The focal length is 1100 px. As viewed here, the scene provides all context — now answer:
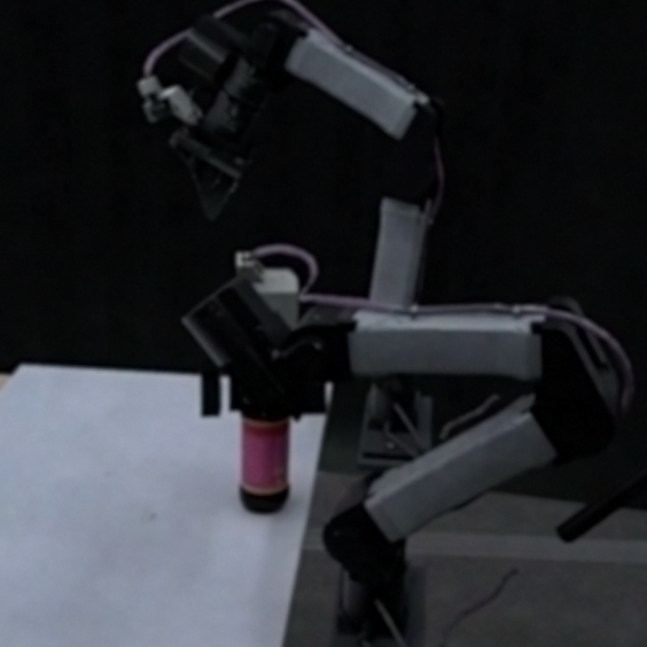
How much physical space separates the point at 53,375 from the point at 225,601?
26.01 inches

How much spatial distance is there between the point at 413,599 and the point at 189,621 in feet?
0.786

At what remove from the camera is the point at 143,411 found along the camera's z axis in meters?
1.636

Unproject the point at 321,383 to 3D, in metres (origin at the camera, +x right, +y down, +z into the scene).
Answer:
(-0.002, 0.065, 1.202)

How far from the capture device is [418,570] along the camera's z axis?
124.9 centimetres

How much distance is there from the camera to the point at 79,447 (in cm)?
152.4

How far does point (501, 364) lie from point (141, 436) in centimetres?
71.4

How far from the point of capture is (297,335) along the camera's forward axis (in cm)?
103.3

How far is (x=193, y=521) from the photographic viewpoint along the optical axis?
4.452 ft

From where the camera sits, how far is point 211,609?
1192 millimetres

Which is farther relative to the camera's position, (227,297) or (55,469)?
(55,469)

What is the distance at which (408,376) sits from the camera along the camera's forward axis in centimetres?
155.4

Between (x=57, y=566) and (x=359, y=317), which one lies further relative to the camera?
(x=57, y=566)

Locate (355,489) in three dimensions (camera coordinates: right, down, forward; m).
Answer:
(0.032, 0.169, 1.125)

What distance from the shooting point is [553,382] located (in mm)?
964

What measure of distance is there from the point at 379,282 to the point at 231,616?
20.06 inches

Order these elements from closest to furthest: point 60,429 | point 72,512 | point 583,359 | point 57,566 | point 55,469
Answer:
point 583,359
point 57,566
point 72,512
point 55,469
point 60,429

